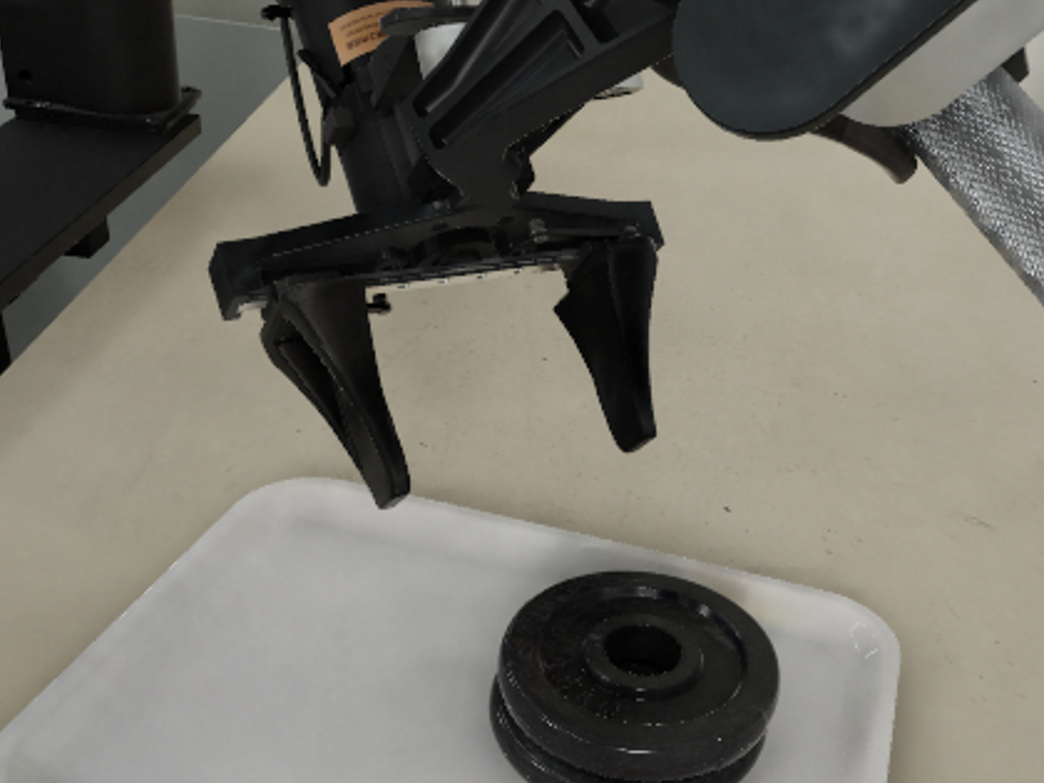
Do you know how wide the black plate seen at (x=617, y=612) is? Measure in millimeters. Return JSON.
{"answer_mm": 92}
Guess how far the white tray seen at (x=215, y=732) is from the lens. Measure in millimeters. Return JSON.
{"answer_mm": 391}
